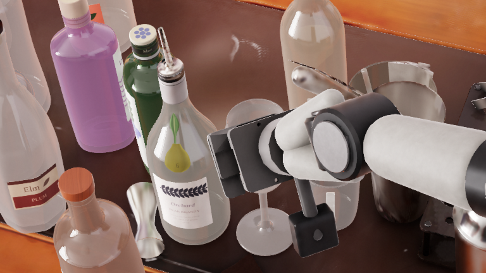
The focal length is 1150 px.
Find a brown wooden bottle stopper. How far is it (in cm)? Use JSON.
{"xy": [76, 186], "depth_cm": 112.8}
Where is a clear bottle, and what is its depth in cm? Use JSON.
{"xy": [199, 208], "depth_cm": 131.1}
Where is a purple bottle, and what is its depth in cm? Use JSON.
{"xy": [88, 109], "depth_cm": 141.3}
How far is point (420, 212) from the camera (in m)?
1.35
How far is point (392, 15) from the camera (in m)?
1.59
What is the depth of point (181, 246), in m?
1.37
